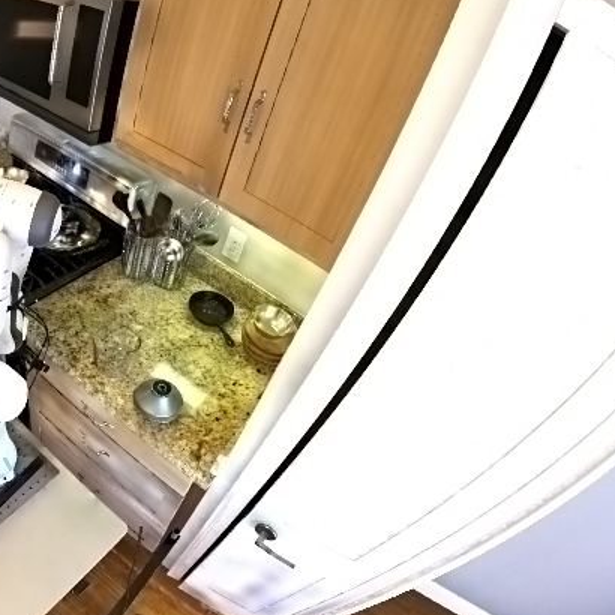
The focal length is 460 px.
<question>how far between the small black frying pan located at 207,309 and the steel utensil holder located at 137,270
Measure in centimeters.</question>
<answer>Roughly 27.6 centimeters.</answer>
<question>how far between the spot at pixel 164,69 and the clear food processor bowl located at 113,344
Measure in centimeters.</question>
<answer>Roughly 77.7 centimeters.</answer>
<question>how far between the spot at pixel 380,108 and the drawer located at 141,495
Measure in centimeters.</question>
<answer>Roughly 130.5 centimeters.</answer>
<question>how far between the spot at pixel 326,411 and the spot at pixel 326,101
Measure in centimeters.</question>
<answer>Roughly 116.4 centimeters.</answer>
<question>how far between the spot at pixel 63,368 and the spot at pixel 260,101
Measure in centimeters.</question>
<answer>Roughly 87.0 centimeters.</answer>
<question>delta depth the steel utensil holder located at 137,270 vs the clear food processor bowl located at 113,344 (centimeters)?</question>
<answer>Roughly 22.5 centimeters.</answer>
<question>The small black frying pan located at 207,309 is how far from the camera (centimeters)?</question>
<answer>Roughly 151.5 centimeters.</answer>
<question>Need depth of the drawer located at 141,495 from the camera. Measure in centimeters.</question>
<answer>Roughly 132.3 centimeters.</answer>
